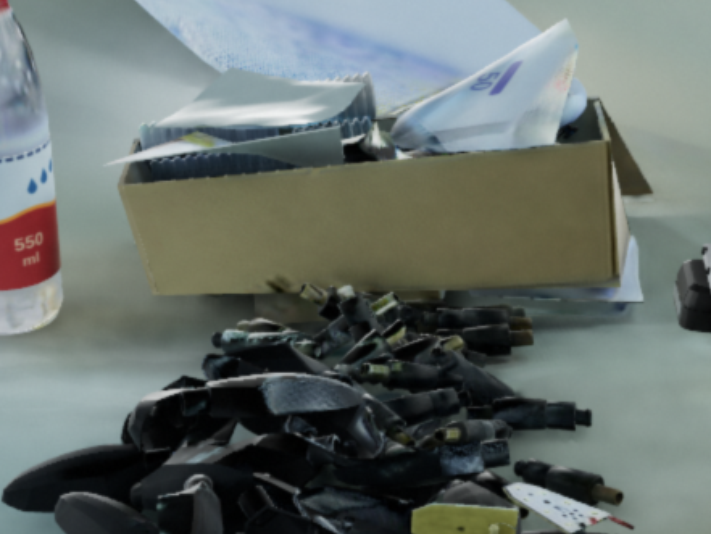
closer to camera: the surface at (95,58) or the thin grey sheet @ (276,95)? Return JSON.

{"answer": "thin grey sheet @ (276,95)"}

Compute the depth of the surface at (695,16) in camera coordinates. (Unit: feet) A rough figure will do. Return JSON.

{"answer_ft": 9}

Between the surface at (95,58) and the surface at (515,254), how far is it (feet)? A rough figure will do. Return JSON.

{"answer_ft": 2}

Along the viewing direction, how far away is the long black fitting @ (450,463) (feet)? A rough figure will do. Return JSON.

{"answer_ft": 6}

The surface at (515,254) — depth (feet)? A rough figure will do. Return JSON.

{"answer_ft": 7}

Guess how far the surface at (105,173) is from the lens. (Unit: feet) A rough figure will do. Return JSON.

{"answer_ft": 8}

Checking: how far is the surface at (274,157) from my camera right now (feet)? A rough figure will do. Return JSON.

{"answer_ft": 7}

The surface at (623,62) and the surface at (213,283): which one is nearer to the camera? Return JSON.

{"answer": "surface at (213,283)"}

